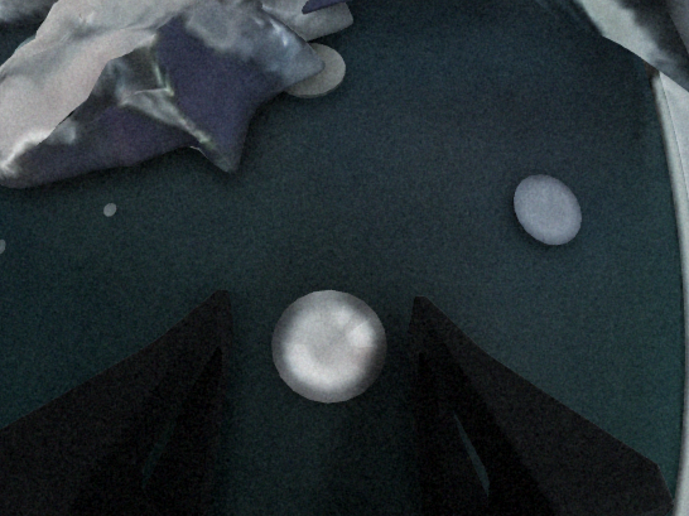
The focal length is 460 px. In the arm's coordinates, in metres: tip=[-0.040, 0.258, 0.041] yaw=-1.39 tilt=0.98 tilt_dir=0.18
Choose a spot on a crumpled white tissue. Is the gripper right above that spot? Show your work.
Crumpled white tissue: at (42, 111)
Spot straight below the gripper: (321, 318)
Error right in the picture ~ -0.098 m
Error up in the picture ~ 0.059 m
Picture right, in the arm's axes = (cos(yaw), sin(yaw)) = (cos(-1.39), sin(-1.39)) = (0.180, -0.984)
Picture up, in the arm's axes = (-sin(yaw), cos(yaw)) = (0.984, 0.180)
Move = error right * picture right + error up * picture up = -0.098 * (0.180, -0.984) + 0.059 * (0.984, 0.180) = (0.040, 0.107) m
Target = tip + move = (-0.040, 0.258) + (0.040, 0.107) = (0.000, 0.365) m
Length of the move = sqrt(0.040**2 + 0.107**2) = 0.114 m
Lined up (within 0.02 m)? 0.114 >= 0.02, so no
